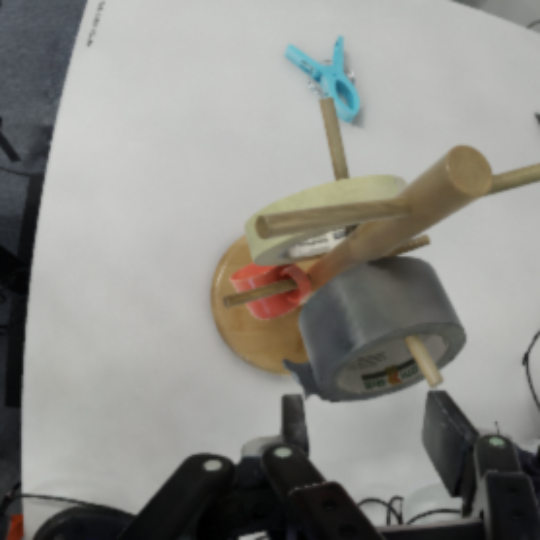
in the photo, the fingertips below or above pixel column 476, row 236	below
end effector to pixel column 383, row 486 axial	287 mm
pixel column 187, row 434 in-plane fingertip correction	left 116 mm; down 163 mm
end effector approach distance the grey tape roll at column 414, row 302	105 mm
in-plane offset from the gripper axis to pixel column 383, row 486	right 97 mm; down 236 mm
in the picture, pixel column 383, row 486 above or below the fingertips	below
